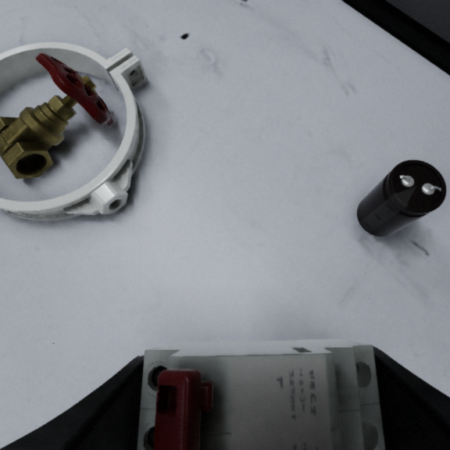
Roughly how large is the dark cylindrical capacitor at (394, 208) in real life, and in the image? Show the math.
Physical size ≈ 5.3 cm
Edges: (370, 233), (435, 168)
Size in the image = √((435 - 370)² + (233 - 168)²) = 92 px
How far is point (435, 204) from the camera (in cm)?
15.4
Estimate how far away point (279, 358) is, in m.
0.077
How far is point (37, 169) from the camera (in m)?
0.207
